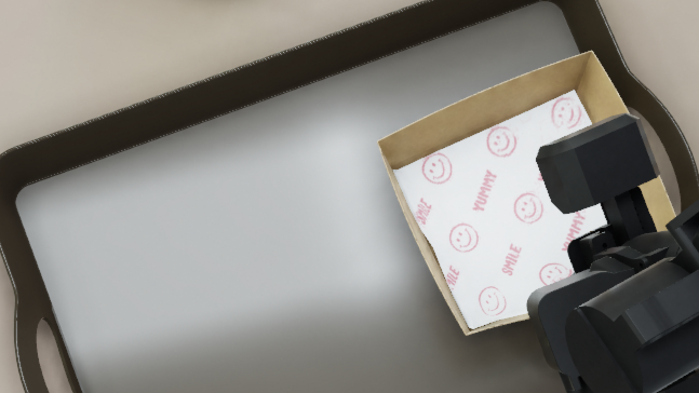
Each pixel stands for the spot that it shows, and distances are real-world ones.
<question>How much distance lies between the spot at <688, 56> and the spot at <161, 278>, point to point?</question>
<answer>~0.35m.</answer>
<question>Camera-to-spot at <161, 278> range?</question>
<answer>~1.52m.</answer>
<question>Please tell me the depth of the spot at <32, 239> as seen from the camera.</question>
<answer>~1.53m.</answer>
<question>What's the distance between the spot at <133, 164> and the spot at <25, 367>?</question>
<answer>~0.15m.</answer>
